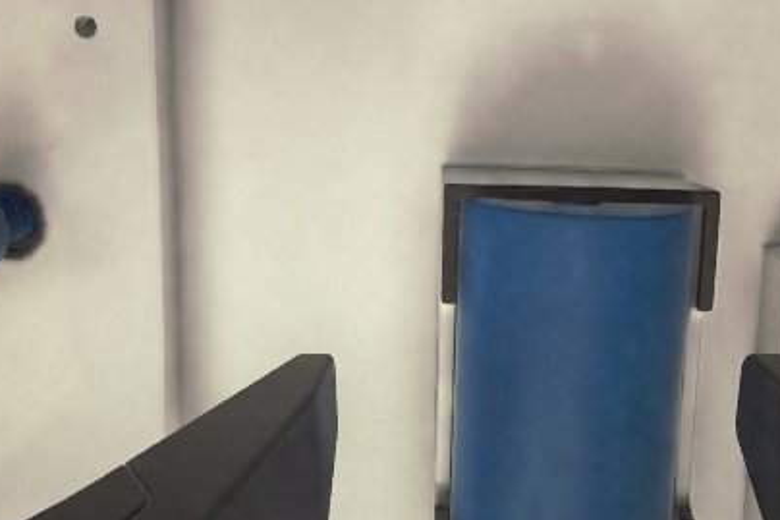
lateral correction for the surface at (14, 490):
Left.
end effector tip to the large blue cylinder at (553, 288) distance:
1.7 centimeters.
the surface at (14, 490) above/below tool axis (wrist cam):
3.7 centimeters down.
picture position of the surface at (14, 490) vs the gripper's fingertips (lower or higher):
Lower.
